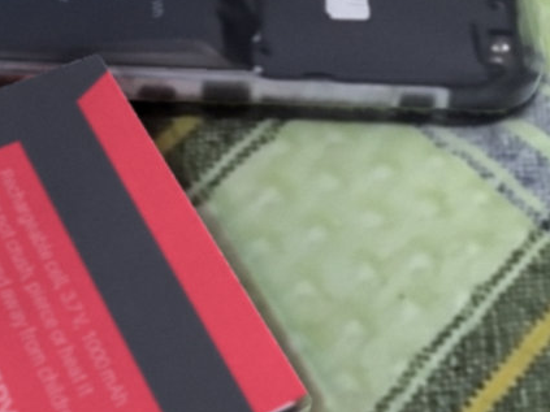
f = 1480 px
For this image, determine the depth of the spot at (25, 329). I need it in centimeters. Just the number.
21
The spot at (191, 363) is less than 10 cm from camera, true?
No
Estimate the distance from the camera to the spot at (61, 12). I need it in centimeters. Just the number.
25
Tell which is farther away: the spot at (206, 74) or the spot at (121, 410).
spot at (206, 74)
